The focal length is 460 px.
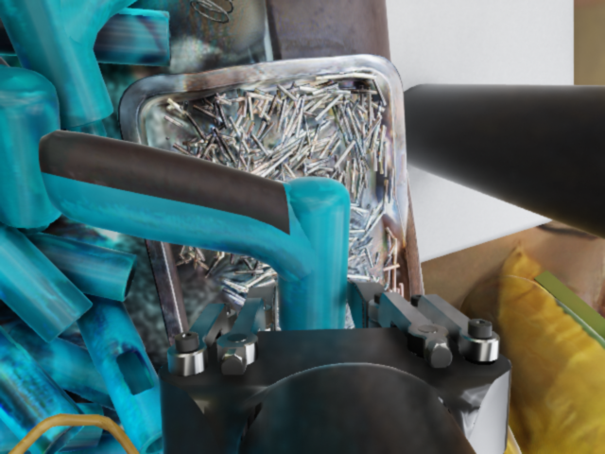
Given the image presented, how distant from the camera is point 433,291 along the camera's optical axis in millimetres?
1135

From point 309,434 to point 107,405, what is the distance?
0.275 meters

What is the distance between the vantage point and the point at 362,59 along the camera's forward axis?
0.938 ft

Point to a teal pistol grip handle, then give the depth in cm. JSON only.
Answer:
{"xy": [154, 200], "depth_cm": 17.7}

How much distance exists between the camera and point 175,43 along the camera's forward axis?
0.283 metres

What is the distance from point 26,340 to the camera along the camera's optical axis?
293 mm

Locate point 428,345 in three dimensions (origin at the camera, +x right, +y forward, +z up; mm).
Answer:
(33, 120, -31)

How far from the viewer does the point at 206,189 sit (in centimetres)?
18.1

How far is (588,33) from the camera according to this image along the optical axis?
823mm

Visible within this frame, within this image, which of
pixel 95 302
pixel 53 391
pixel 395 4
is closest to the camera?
pixel 53 391

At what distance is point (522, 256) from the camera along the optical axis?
1168 mm

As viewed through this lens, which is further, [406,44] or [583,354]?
[583,354]

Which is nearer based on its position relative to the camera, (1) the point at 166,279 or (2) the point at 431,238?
(1) the point at 166,279

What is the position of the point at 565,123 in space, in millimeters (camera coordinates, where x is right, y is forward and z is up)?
(221, 385, 87)

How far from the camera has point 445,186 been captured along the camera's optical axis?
77.1 centimetres

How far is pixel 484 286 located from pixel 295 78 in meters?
1.004

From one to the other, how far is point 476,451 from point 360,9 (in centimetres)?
28.2

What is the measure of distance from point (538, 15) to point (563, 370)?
2.157ft
